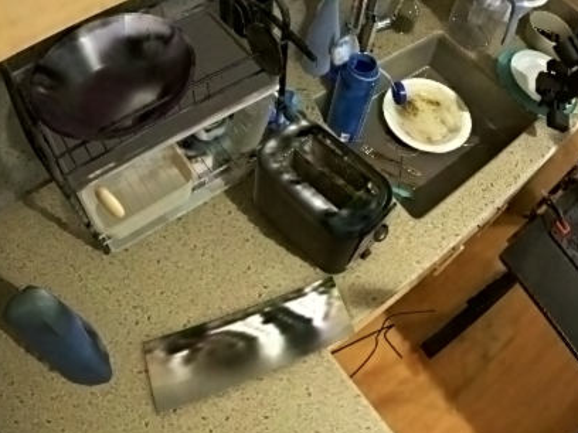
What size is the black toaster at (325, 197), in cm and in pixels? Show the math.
True span: about 26.9 cm
Endpoints: (268, 140), (373, 244)
Span in pixels = sqrt((373 - 268)^2 + (244 - 140)^2) = 148 px
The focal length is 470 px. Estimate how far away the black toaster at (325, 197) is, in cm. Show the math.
Distance from the camera = focal length * true span / span in pixels = 470 * 26.9 / 148 = 85.4 cm
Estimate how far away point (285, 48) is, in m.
0.777
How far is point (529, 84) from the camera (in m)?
1.190
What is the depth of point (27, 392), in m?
0.734
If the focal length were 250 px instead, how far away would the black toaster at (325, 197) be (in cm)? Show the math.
Distance from the camera = focal length * true span / span in pixels = 250 * 26.9 / 148 = 45.4 cm
